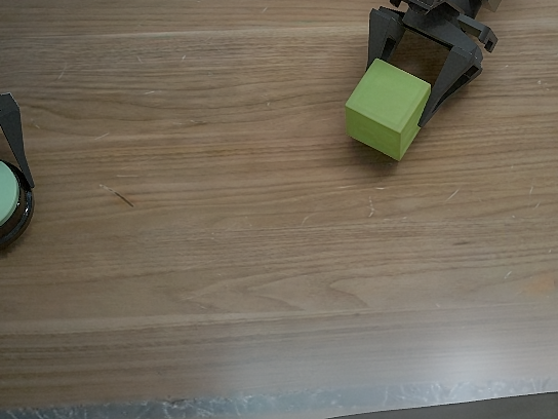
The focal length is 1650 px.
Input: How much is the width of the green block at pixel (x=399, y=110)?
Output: The physical width of the green block at pixel (x=399, y=110) comes out to 0.06 m.
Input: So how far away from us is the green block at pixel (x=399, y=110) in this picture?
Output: From the viewpoint of this photo, the green block at pixel (x=399, y=110) is 1.41 m away.
